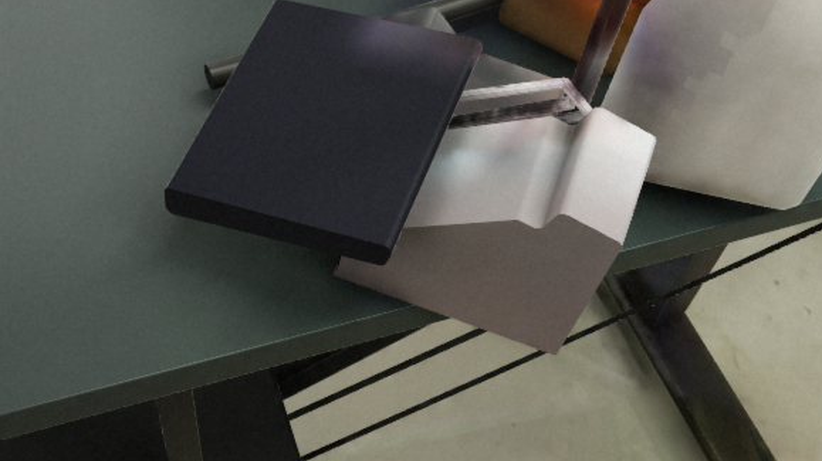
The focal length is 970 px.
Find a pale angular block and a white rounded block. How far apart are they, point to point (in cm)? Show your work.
Pale angular block: at (503, 248), depth: about 33.9 cm
White rounded block: at (782, 84), depth: about 36.6 cm
Gap across the image: about 12.3 cm
Depth gap = 36.6 - 33.9 = 2.7 cm
Distance = sqrt(gap across the image^2 + depth gap^2) = sqrt(12.3^2 + 2.7^2) = 12.6 cm
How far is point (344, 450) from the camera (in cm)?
119.0
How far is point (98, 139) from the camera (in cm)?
41.4
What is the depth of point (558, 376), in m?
1.30
